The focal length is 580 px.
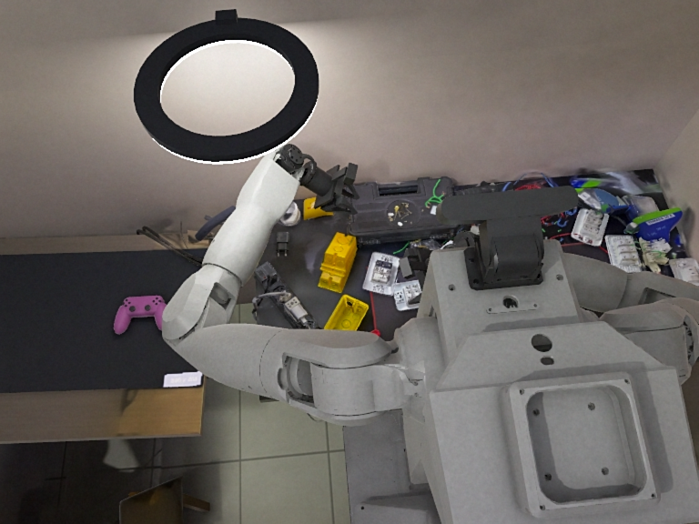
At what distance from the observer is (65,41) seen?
3.748ft

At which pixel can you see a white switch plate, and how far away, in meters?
(387, 263), 1.567 meters

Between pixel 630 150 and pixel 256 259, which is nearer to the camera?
pixel 256 259

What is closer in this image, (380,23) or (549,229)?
(380,23)

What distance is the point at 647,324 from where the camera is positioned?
0.805m

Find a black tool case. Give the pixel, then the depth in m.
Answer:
(379,223), 1.585 m

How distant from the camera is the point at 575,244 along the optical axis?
1609mm

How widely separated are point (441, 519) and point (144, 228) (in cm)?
117.8

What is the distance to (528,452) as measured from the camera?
56.0cm

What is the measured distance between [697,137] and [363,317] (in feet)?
3.281

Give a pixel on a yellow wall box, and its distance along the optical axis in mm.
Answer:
(328, 280), 1528 mm

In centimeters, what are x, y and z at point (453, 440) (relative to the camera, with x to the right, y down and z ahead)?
(11.0, 18.9, 61.0)

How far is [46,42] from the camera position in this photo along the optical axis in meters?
1.140

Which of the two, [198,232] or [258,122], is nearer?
[258,122]

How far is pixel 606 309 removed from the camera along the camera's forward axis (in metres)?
1.204

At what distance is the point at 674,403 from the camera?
2.038 ft

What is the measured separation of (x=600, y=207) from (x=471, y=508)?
4.134ft

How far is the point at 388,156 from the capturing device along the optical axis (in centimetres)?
156.5

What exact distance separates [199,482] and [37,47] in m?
1.494

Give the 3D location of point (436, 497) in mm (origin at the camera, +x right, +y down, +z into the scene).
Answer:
(146, 397, 974)
